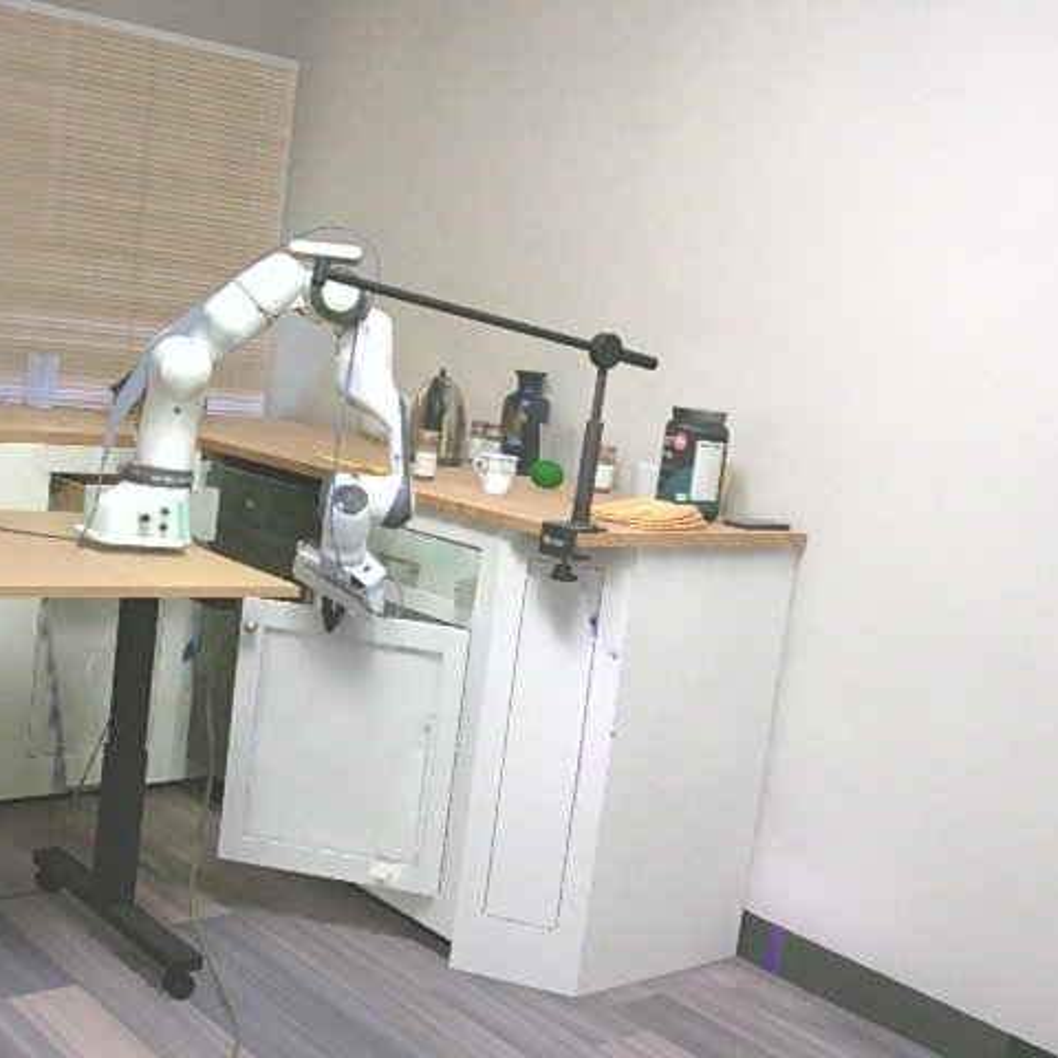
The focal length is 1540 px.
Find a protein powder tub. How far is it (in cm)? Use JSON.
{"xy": [679, 470], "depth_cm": 316.3}
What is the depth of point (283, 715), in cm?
319.2
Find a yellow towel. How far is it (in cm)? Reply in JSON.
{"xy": [691, 521], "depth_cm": 303.6}
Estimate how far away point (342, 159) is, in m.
4.518
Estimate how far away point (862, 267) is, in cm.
312.1
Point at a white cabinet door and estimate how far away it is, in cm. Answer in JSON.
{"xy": [366, 735], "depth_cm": 316.2}
